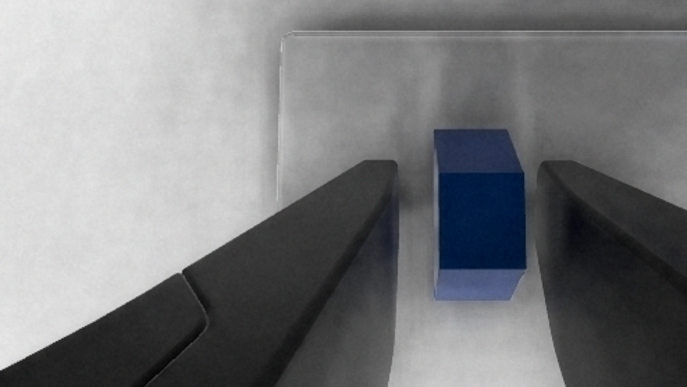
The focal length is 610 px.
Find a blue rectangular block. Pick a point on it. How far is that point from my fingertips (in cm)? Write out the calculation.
Where the fingertips would meet: at (466, 203), depth ≈ 7.5 cm
Blue rectangular block: at (469, 195), depth ≈ 6.3 cm
Forward = object depth - fingertip depth = 6.3 - 7.5 = -1.2 cm
Right of the fingertips ≈ -0.1 cm
Down from the fingertips ≈ -0.3 cm
Straight-line distance = sqrt(forward^2 + right^2 + down^2) = sqrt((-1.2)^2 + (-0.1)^2 + (-0.3)^2) = 1.2 cm
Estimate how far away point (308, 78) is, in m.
0.08
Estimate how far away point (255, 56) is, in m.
0.09
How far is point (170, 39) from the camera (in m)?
0.09
